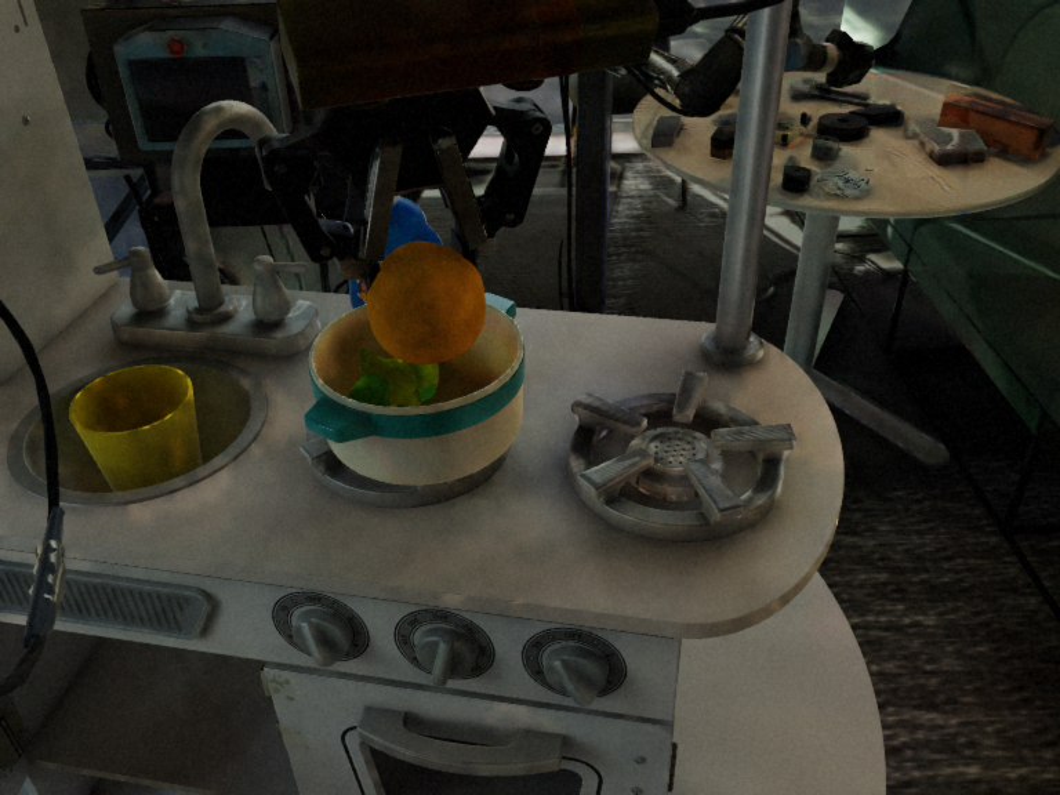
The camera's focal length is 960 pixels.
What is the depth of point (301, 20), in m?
0.327
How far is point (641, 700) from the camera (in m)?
0.543
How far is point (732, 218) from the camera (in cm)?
63.7
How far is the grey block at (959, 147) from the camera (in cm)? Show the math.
Real size ≈ 14.5 cm
Edge pixels: (918, 144), (986, 150)
Size in pixels = √((986 − 918)² + (150 − 144)²) = 68 px
Distance from the camera = focal length × real size / size in pixels = 960 × 14.5 / 68 = 204.7 cm
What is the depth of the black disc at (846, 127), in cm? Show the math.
Real size ≈ 10.9 cm
Edge pixels: (817, 127), (866, 127)
Size in pixels = 866 − 817 = 49 px
Distance from the camera = focal length × real size / size in pixels = 960 × 10.9 / 49 = 213.6 cm
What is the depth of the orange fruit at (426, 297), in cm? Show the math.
Real size ≈ 6.2 cm
Edge pixels: (426, 241), (426, 364)
Size in pixels = 364 − 241 = 123 px
Distance from the camera = focal length × real size / size in pixels = 960 × 6.2 / 123 = 48.4 cm
